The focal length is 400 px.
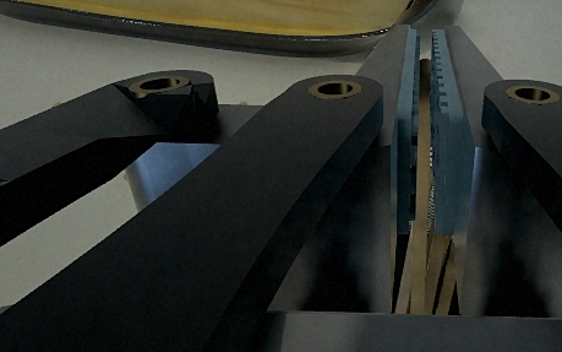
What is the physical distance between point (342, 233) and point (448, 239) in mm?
107

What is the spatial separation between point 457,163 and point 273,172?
0.113ft

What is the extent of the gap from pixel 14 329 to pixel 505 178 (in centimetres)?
3.8

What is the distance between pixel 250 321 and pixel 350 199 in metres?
0.024

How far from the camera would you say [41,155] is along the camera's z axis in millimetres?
39

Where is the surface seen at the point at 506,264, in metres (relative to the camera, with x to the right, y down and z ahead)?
(0.028, 0.011, 0.044)

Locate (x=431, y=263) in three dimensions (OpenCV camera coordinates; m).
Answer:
(0.057, 0.033, 0.143)

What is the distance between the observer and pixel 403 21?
24.3cm

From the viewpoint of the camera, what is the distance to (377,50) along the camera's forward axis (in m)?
0.078

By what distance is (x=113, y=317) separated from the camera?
0.023 metres

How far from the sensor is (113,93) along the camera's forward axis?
5.1 cm

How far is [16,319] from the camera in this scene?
0.024 m

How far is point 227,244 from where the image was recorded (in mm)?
26

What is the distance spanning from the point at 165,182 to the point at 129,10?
0.356m

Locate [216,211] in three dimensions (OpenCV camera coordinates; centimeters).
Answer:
(-0.3, 0.2, 2.8)

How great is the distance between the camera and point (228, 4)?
0.342 meters

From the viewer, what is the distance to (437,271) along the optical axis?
14.4 centimetres

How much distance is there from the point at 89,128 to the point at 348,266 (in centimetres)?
3.0
